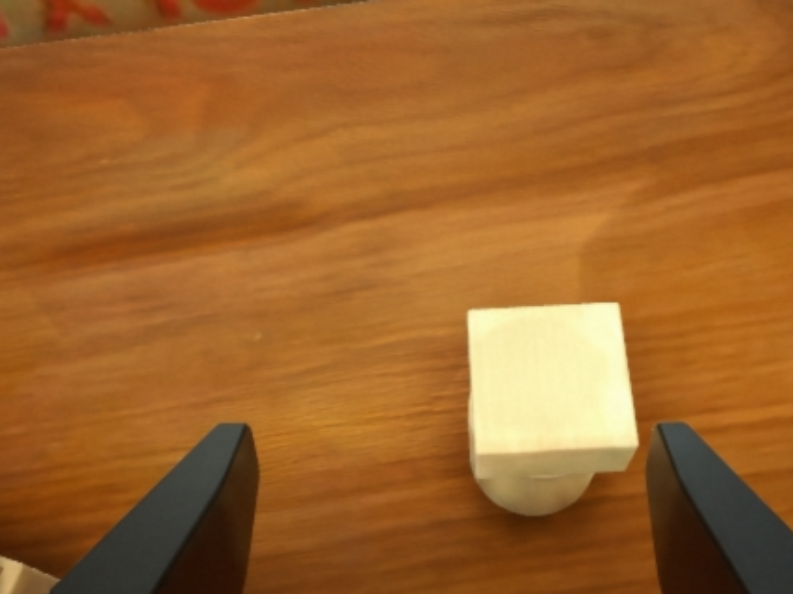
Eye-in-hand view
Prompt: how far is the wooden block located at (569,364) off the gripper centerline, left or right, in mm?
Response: Right by 21 mm.

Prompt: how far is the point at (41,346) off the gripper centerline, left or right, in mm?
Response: Left by 103 mm.

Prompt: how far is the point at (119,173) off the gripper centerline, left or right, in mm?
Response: Left by 92 mm.

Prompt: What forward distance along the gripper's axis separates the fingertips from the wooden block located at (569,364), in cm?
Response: 3.8 cm.

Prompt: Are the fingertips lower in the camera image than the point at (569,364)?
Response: Yes.

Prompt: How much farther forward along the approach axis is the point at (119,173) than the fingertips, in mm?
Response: 130 mm.

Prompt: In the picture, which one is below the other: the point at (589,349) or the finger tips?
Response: The finger tips.

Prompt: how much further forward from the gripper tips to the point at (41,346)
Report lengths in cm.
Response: 8.3 cm.

